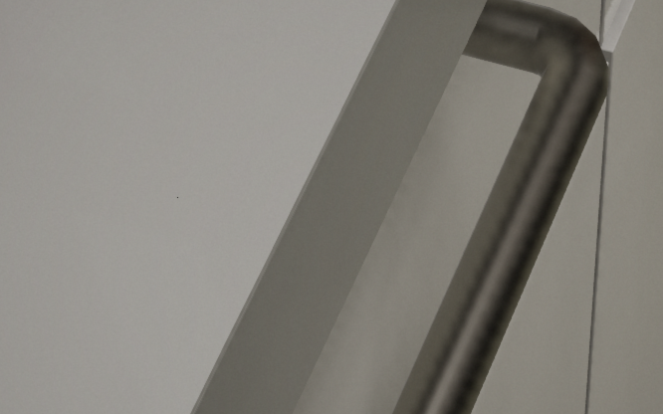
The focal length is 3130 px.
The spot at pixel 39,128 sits 0.37 m from the camera.
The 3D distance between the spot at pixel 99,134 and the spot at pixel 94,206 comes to 0.01 m.
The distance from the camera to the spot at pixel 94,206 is 0.37 m.
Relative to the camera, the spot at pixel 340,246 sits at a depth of 0.39 m.
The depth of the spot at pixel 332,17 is 0.38 m.
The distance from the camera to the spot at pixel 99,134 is 0.37 m.
